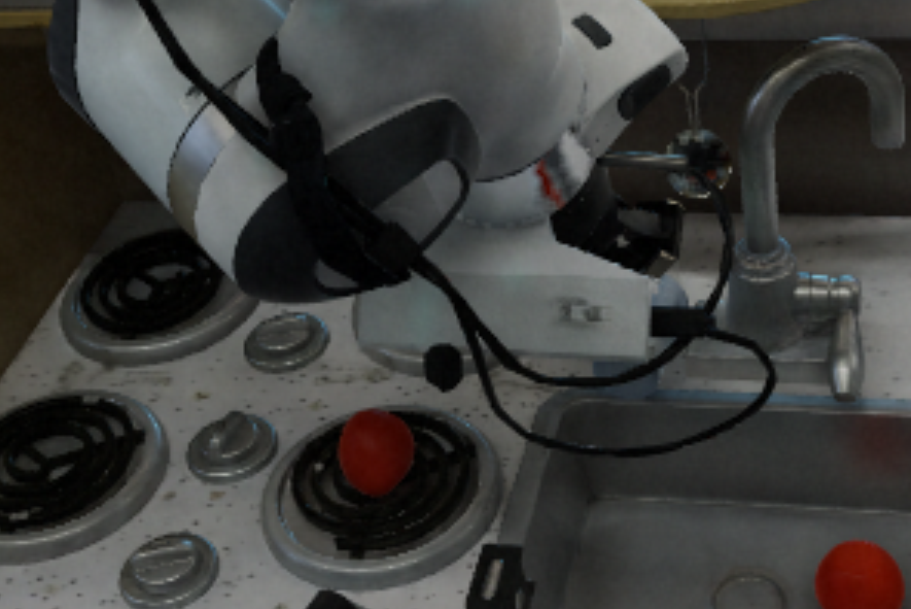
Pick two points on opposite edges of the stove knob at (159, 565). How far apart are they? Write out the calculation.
Physical size ≈ 3.6 cm
Edge pixels: (132, 565), (199, 565)
Apparent size = 199 − 132 = 67 px
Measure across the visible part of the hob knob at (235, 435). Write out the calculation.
Physical size ≈ 3.5 cm
Edge pixels: (208, 463), (251, 420)
Apparent size = √((251 − 208)² + (463 − 420)²) = 61 px
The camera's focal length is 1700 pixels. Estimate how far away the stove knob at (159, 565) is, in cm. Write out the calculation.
Depth = focal length × physical size / apparent size = 1700 × 3.6 / 67 = 91.3 cm
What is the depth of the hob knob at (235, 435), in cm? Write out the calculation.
Depth = focal length × physical size / apparent size = 1700 × 3.5 / 61 = 97.5 cm
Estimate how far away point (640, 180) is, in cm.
111.3
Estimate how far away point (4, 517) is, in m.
0.940
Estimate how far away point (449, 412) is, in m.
0.972
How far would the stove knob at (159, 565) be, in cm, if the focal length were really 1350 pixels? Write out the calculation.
Depth = focal length × physical size / apparent size = 1350 × 3.6 / 67 = 72.5 cm
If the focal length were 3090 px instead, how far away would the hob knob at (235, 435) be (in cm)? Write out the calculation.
Depth = focal length × physical size / apparent size = 3090 × 3.5 / 61 = 177.3 cm
